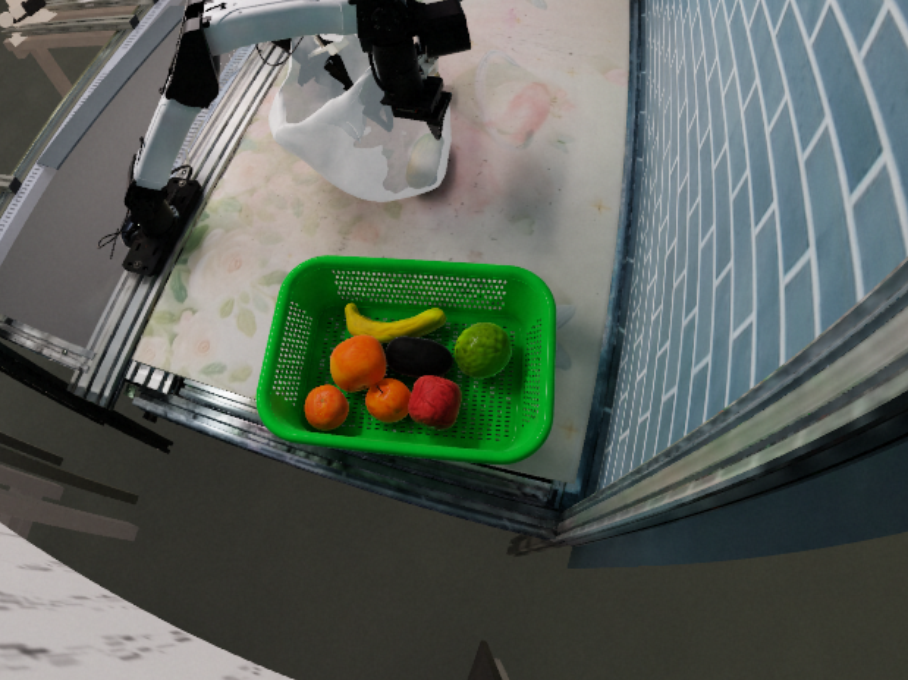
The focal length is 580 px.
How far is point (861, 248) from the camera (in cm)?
19.4
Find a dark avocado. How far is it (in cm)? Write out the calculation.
Location: (423, 356)
Edges: (386, 352), (452, 363)
Apparent size = sqrt((452 - 386)^2 + (363 - 352)^2) = 67 px
True size ≈ 9.2 cm
Distance = focal length * true size / apparent size = 580 * 9.2 / 67 = 79.6 cm
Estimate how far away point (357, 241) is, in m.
0.928
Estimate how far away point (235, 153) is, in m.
1.060
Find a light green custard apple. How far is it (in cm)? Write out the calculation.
Location: (476, 342)
Edges: (457, 363), (508, 337)
Apparent size = sqrt((508 - 457)^2 + (363 - 337)^2) = 57 px
True size ≈ 7.6 cm
Distance = focal length * true size / apparent size = 580 * 7.6 / 57 = 77.3 cm
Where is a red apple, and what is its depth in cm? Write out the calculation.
Location: (442, 400)
Edges: (410, 394), (460, 406)
Apparent size = sqrt((460 - 410)^2 + (406 - 394)^2) = 51 px
True size ≈ 6.6 cm
Distance = focal length * true size / apparent size = 580 * 6.6 / 51 = 75.1 cm
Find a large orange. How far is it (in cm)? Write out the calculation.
Location: (367, 364)
Edges: (331, 372), (384, 354)
Apparent size = sqrt((384 - 331)^2 + (372 - 354)^2) = 56 px
True size ≈ 7.4 cm
Distance = focal length * true size / apparent size = 580 * 7.4 / 56 = 76.6 cm
